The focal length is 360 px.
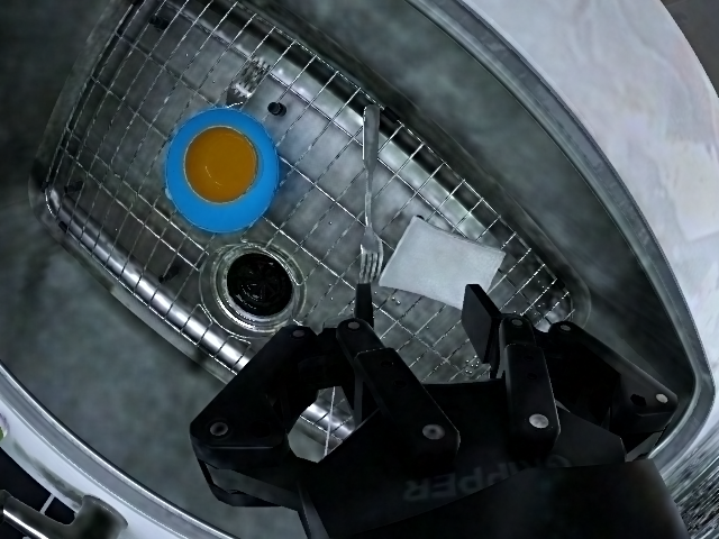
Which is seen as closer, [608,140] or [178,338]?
[608,140]

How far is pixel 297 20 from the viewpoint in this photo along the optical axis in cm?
28.3

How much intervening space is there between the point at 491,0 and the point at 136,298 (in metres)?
0.475

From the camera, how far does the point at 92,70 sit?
291mm

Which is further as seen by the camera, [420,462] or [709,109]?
[709,109]

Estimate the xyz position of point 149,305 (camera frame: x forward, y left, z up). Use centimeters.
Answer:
(39.7, 26.7, -4.6)

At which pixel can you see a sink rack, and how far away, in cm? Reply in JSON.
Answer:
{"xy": [157, 24], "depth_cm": 28.2}

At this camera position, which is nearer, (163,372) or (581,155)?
(581,155)

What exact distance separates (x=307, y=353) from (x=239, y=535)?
304 mm

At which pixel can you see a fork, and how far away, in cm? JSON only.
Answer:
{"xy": [370, 113], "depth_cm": 30.6}

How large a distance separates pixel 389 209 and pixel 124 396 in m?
0.350

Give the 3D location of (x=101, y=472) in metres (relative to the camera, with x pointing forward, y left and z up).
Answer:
(0.224, 0.233, -0.183)

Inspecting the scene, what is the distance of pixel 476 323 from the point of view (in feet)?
0.481

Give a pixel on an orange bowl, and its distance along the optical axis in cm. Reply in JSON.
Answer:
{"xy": [226, 167], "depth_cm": 33.0}

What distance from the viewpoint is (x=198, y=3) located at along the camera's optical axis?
29.2 centimetres

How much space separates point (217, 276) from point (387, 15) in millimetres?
356

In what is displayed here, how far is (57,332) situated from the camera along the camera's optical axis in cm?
28.1

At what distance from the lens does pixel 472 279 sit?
0.345 meters

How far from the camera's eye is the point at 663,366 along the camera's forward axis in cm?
23.7

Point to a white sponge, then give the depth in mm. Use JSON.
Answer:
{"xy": [449, 261], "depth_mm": 340}

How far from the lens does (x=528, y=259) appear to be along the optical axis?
38.7 cm
